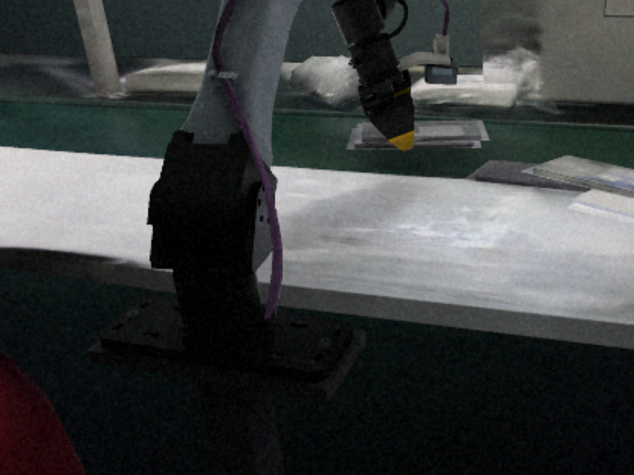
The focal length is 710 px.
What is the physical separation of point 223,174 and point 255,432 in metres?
0.224

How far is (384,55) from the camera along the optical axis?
90.8 cm

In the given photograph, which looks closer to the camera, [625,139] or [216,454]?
[216,454]

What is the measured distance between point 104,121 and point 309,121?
36.5cm

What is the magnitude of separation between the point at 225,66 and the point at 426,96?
2.265ft

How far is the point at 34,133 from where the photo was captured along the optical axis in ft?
4.139

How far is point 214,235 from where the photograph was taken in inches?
21.53

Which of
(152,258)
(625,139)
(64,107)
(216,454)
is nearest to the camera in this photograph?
(152,258)

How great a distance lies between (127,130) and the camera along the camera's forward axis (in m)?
1.236

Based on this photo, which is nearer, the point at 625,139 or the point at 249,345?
the point at 249,345

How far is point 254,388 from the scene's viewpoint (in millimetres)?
550

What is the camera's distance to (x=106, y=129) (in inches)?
49.39

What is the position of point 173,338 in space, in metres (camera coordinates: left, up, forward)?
(0.112, -0.080, 0.590)

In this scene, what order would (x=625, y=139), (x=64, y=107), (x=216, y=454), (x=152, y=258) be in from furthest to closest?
(x=64, y=107) → (x=625, y=139) → (x=216, y=454) → (x=152, y=258)

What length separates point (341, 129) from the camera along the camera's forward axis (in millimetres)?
1150

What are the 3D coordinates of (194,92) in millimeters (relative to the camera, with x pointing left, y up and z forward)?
(230, 279, 1414)

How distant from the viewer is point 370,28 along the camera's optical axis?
89.3 cm

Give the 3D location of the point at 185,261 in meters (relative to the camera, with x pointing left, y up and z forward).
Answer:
(0.096, -0.018, 0.550)

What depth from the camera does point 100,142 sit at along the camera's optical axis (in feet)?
3.880

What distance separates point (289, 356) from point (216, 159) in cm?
15.7

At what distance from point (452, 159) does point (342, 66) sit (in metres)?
0.405

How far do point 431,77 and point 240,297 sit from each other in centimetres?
48.3
